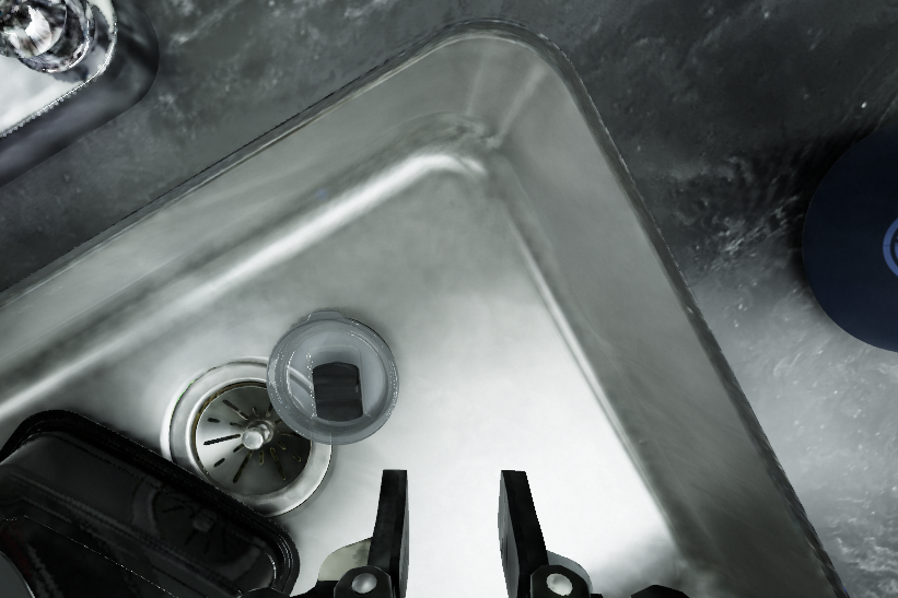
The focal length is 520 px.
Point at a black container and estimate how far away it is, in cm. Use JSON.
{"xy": [106, 544], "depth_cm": 32.1}
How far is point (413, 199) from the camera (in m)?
0.348
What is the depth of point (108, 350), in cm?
35.6
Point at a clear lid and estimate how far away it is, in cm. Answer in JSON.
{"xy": [346, 382], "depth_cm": 35.2}
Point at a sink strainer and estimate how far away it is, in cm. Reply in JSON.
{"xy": [249, 454], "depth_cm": 39.5}
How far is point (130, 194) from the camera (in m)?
0.207
